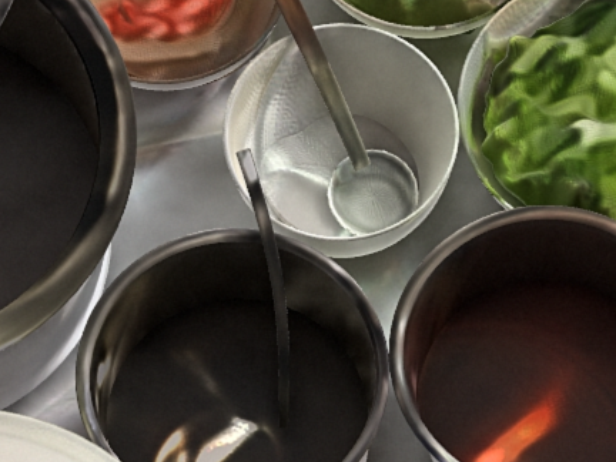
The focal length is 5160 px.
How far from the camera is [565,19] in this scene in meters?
2.903

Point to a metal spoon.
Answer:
(360, 188)

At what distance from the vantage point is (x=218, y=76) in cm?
290.6

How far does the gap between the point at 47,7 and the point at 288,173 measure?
188mm

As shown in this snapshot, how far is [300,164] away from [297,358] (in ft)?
0.414

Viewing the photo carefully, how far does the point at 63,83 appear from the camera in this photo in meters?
2.891

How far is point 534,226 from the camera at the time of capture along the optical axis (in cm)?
281.0

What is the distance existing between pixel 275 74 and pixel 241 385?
0.179 metres

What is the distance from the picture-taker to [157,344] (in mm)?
2861

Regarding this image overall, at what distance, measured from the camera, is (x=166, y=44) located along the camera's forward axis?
9.618 feet

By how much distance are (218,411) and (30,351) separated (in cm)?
11.0

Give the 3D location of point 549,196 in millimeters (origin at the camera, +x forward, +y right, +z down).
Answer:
(2851, 133, -19)

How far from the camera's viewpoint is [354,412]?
284.3 cm

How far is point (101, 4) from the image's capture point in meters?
2.942

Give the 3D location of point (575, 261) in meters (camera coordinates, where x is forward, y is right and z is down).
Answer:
(2.841, 0.147, 0.017)
